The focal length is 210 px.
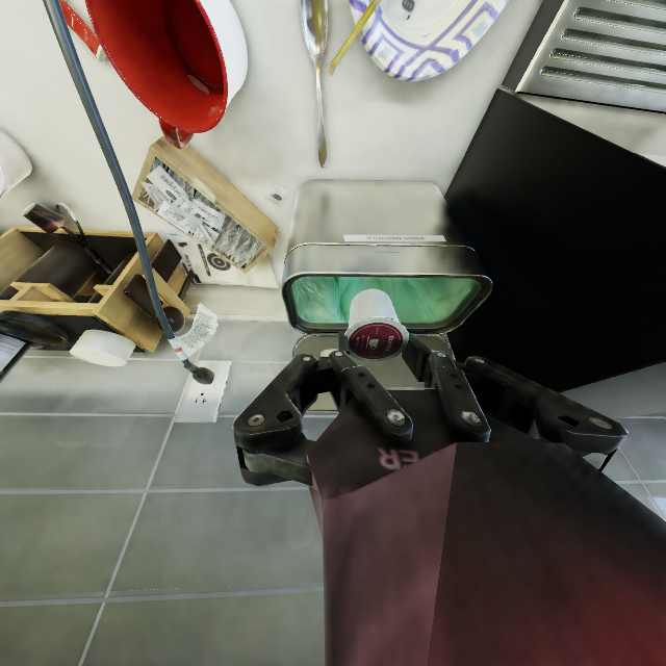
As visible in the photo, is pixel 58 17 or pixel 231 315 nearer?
pixel 58 17

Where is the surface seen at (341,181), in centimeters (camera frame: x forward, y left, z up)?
(32.2, -1.4, 23.4)

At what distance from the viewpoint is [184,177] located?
0.269m

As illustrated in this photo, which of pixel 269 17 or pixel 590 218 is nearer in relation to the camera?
pixel 590 218

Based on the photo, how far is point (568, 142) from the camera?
173 mm

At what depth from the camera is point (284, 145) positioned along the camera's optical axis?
11.45 inches

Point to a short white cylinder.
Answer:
[94,341]

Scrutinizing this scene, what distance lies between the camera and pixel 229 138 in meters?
0.285

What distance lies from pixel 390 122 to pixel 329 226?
0.547ft

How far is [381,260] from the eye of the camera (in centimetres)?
22.3

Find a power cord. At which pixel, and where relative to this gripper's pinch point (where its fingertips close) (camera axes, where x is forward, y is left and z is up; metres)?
(123, 190), offset (0.032, 0.238, 0.148)

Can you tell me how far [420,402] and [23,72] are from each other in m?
0.528

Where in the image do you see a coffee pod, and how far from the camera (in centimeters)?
[368, 330], 15.1 centimeters

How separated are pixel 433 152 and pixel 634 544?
41.0cm

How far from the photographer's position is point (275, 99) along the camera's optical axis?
0.255m

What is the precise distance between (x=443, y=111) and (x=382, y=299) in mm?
291

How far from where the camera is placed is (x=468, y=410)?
74 millimetres

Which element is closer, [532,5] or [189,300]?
[532,5]

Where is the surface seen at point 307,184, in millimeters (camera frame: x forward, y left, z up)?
(318, 39, 227)

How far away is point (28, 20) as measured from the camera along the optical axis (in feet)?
0.684
